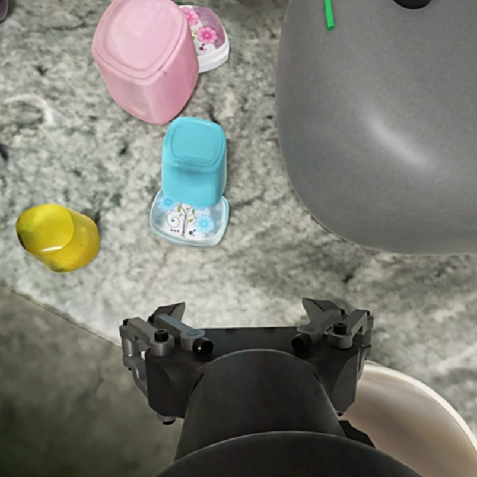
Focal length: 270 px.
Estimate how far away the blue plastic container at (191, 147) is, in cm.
43.9
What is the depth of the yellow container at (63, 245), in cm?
41.1
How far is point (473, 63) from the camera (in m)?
0.31
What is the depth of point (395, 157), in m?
0.31
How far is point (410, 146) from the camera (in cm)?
30.2
